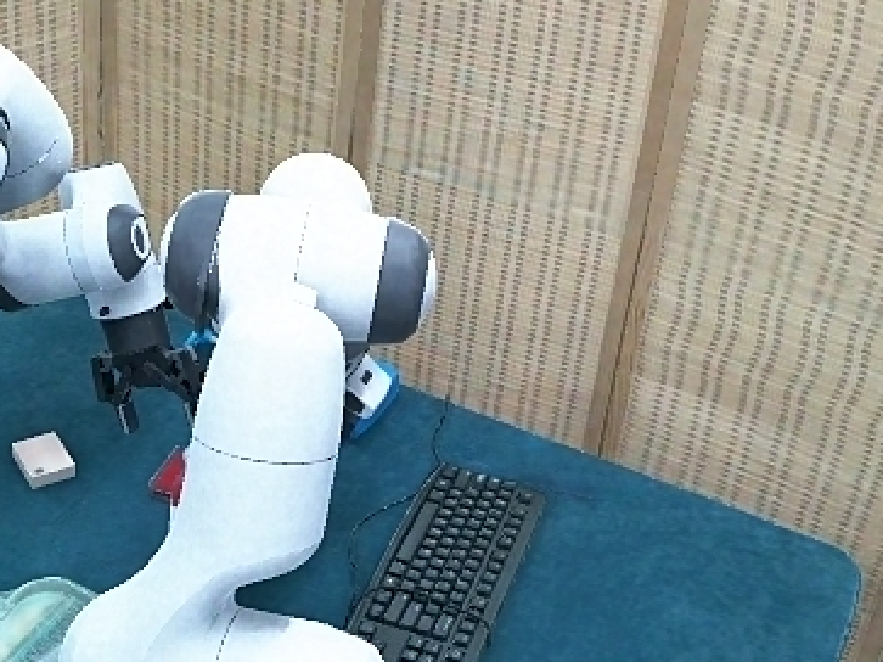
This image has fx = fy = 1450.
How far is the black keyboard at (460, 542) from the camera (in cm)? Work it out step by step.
Physical size ≈ 15.8 cm
Opposite edges: (402, 520), (520, 566)
Size in the image = √((520 - 402)² + (566 - 520)²) = 127 px
Depth = focal length · physical size / size in the image = 1450 · 15.8 / 127 = 180.4 cm
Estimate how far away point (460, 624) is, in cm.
167.3
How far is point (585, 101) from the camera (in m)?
2.037
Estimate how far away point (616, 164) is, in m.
2.058
